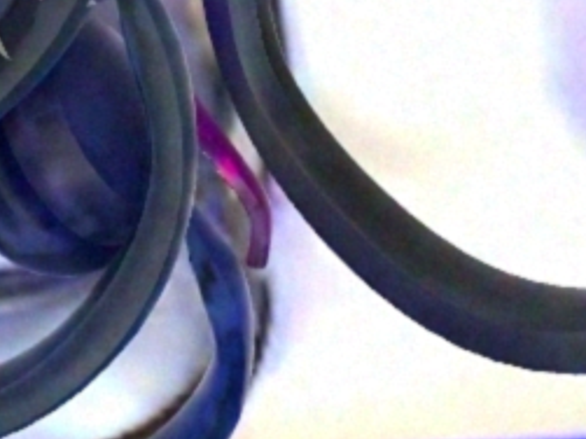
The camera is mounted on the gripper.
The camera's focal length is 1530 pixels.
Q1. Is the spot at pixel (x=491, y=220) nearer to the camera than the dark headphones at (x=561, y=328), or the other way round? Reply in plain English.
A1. The dark headphones at (x=561, y=328) sits closer.

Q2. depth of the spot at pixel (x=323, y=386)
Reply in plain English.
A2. I'd estimate 47.7 cm.

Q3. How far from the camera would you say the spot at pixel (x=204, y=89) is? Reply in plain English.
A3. Close to 43.1 cm.

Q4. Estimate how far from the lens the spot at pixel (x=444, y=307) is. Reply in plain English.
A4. Around 37.1 cm.

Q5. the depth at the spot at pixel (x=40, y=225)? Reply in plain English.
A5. 37.6 cm or so.

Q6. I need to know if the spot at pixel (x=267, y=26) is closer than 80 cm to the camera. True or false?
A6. True.

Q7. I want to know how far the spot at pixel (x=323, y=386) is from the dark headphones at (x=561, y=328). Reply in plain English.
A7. Around 13.6 cm.

